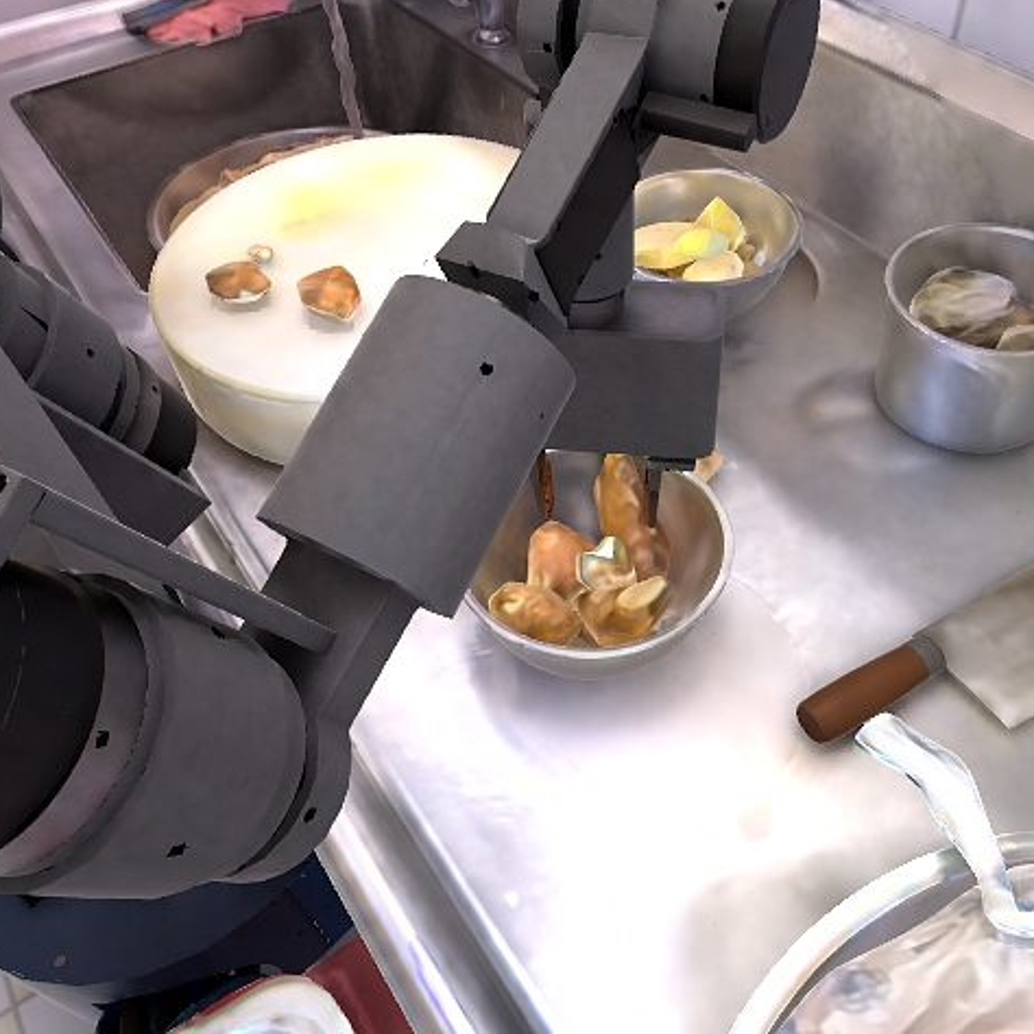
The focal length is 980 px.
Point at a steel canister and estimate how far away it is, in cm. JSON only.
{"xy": [1019, 400], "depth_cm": 70.4}
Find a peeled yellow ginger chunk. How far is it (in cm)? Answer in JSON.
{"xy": [720, 227], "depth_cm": 84.7}
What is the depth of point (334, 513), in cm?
28.9
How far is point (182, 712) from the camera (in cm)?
22.7
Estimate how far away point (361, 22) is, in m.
1.382
